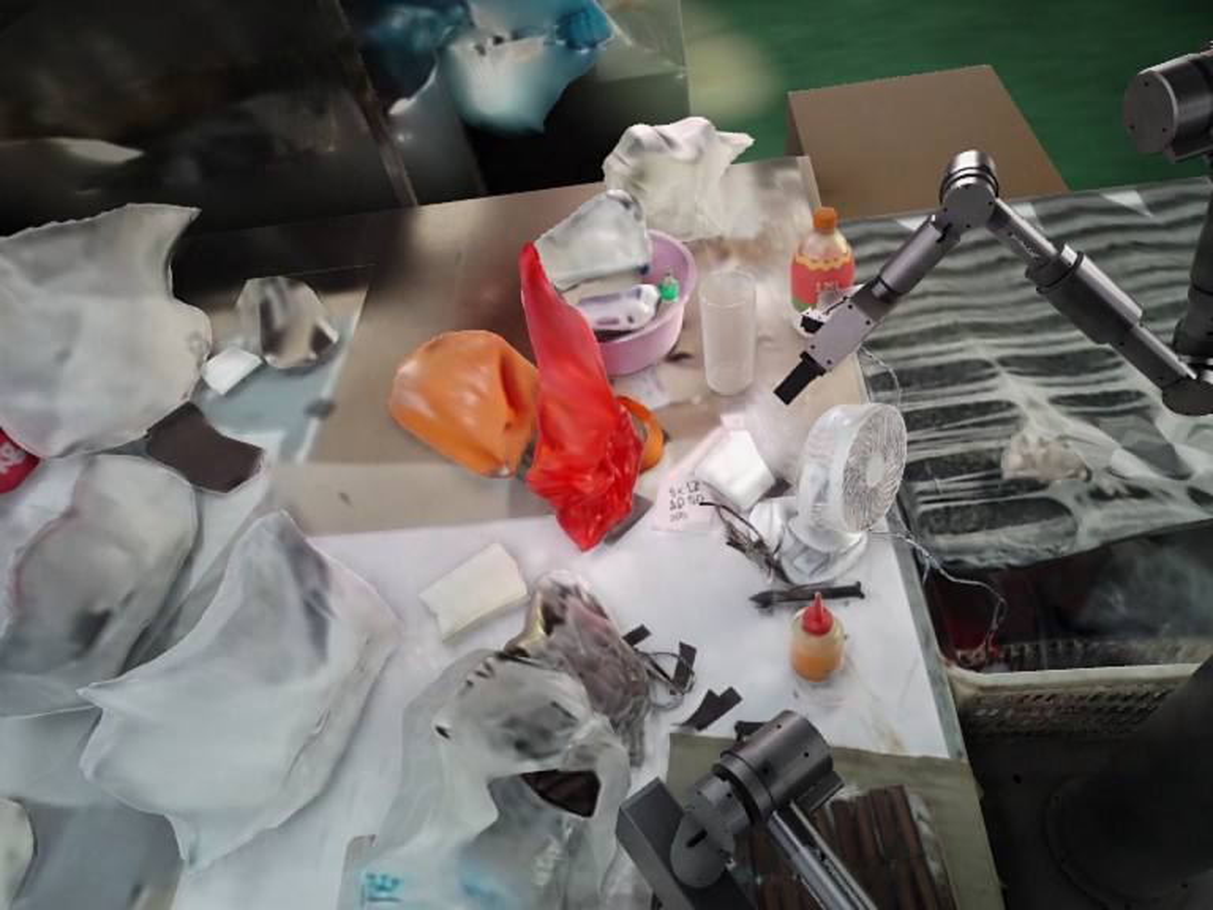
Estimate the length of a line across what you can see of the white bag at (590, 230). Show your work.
Actual span: about 11.9 cm
Edge pixels: (585, 202), (599, 276)
Apparent span = sqrt((599 - 585)^2 + (276 - 202)^2) = 75 px
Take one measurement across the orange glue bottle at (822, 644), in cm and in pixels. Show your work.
Actual span: about 6.3 cm
Edge pixels: (788, 644), (844, 644)
Apparent span = 844 - 788 = 56 px
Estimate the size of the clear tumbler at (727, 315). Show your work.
Actual span: about 19.5 cm
Edge pixels: (727, 270), (727, 394)
Apparent span = 394 - 270 = 124 px
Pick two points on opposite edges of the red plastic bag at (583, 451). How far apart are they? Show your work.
Actual span: about 38.7 cm
Edge pixels: (579, 282), (586, 551)
Apparent span = sqrt((586 - 579)^2 + (551 - 282)^2) = 269 px
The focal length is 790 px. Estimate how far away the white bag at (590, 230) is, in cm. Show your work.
Distance = focal length * actual span / apparent span = 790 * 11.9 / 75 = 125.3 cm
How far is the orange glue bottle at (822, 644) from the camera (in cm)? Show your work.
Distance = focal length * actual span / apparent span = 790 * 6.3 / 56 = 88.9 cm
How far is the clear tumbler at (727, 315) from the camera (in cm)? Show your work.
Distance = focal length * actual span / apparent span = 790 * 19.5 / 124 = 124.2 cm
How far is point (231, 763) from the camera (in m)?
0.856
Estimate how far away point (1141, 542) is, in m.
1.191
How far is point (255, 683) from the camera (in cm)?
90.5
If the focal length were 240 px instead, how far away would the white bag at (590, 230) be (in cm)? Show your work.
Distance = focal length * actual span / apparent span = 240 * 11.9 / 75 = 38.1 cm
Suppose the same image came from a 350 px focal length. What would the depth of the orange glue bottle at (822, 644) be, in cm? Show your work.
Distance = focal length * actual span / apparent span = 350 * 6.3 / 56 = 39.4 cm
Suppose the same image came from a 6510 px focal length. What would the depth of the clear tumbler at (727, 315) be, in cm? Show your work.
Distance = focal length * actual span / apparent span = 6510 * 19.5 / 124 = 1023.8 cm
